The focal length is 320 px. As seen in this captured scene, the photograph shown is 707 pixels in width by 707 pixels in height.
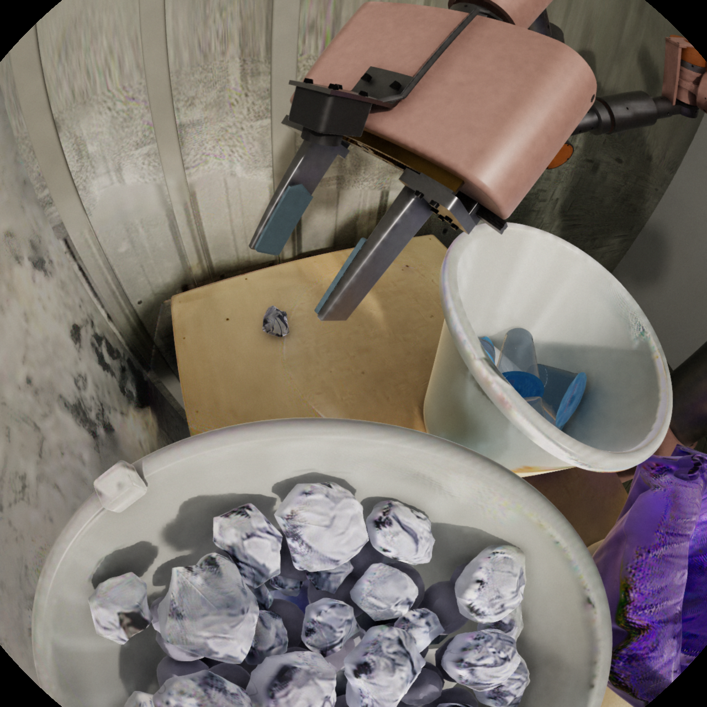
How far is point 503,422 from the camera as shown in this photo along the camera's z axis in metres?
0.220

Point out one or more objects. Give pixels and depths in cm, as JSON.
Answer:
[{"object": "paper ball", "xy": [307, 509], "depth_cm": 13.8}]

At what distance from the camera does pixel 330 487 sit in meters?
0.154

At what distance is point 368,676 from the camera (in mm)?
90

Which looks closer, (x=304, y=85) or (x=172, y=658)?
(x=304, y=85)

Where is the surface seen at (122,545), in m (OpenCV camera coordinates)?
(-0.125, 0.104, 0.117)

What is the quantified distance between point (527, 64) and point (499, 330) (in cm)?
38.9

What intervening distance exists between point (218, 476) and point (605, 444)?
0.351m

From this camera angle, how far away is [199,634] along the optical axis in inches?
3.17

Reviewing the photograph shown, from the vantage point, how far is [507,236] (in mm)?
314

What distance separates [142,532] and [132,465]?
0.155 ft

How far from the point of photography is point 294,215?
0.565 ft

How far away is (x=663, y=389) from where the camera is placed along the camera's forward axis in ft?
0.690

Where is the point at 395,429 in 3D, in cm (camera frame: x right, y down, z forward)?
(1.9, 3.5, 14.3)

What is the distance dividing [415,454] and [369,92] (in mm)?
167

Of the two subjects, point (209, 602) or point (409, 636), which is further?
point (409, 636)

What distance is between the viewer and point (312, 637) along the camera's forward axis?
0.367 feet

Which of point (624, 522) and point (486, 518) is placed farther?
point (624, 522)
